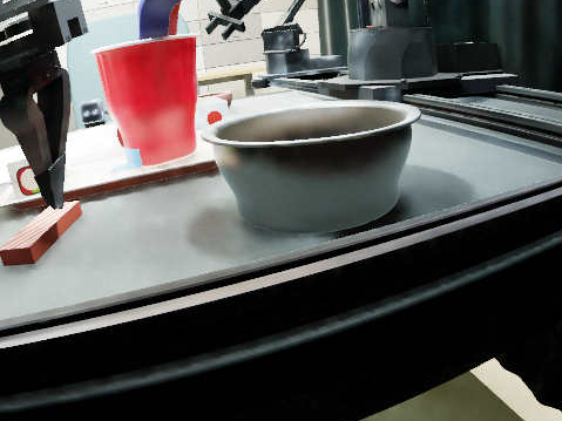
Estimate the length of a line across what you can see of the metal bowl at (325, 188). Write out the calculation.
True span ≈ 9.3 cm
Edge pixels: (222, 175), (407, 160)
Span in pixels = √((407 - 222)² + (175 - 160)²) = 186 px
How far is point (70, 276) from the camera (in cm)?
19.1
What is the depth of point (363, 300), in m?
0.15
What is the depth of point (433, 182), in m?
0.27
